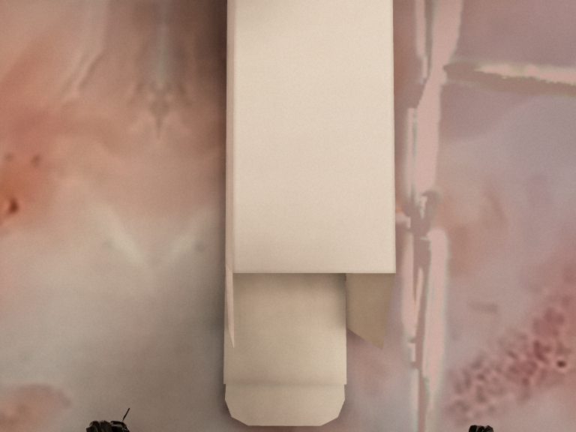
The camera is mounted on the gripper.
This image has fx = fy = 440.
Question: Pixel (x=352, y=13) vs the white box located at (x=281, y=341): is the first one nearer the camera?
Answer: Yes.

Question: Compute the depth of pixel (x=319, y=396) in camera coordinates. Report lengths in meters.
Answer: Approx. 0.142 m.

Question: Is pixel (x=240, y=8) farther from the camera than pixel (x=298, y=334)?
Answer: No.

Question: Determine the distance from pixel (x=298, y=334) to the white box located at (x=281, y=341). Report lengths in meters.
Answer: Approx. 0.006 m.

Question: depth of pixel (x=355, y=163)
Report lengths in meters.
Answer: Approx. 0.111 m.

